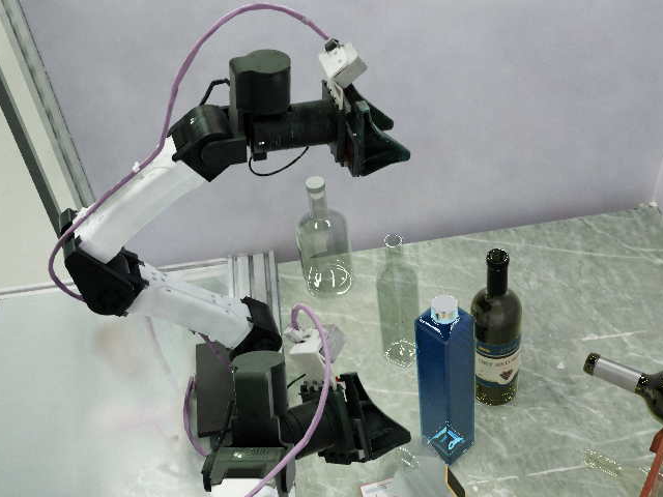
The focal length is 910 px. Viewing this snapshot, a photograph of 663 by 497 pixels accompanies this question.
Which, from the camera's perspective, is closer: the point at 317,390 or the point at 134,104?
the point at 317,390

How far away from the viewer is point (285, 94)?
1.100 metres

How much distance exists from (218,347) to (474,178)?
542 mm

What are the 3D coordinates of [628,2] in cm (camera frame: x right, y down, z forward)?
(46.3, -38.4, 142.0)

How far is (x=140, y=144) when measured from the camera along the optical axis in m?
1.502

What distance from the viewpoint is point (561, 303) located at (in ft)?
5.006

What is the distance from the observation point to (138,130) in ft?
4.862

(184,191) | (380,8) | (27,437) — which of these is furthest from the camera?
(27,437)

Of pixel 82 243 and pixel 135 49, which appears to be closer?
pixel 82 243

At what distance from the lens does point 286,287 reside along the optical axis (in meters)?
1.620

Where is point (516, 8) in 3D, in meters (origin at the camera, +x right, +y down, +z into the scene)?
(0.284, -0.368, 1.397)

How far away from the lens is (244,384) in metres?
0.943

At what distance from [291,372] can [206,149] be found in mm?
507

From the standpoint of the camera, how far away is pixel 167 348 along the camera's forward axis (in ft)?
5.077

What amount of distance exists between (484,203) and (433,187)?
4.28 inches

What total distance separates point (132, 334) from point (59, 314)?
0.521 ft

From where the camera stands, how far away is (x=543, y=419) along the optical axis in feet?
4.488

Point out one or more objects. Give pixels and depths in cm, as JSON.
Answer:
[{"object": "clear empty glass bottle", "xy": [392, 273], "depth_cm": 133.1}, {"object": "blue square bottle", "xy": [439, 400], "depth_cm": 122.9}]
